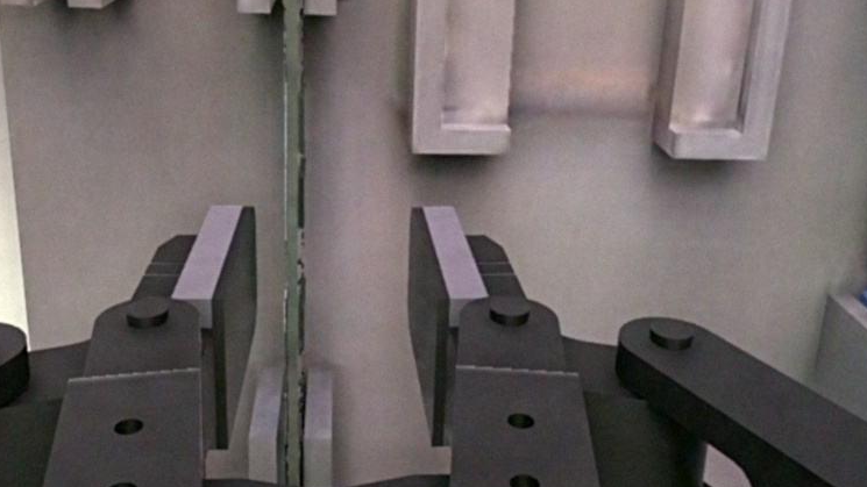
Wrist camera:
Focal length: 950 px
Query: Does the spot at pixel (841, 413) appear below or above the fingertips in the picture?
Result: below
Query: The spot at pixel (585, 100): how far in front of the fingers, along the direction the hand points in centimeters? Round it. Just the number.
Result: 3
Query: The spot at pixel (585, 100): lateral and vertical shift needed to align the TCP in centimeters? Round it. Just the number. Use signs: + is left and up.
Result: -5, 2
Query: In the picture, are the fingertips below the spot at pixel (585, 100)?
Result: yes
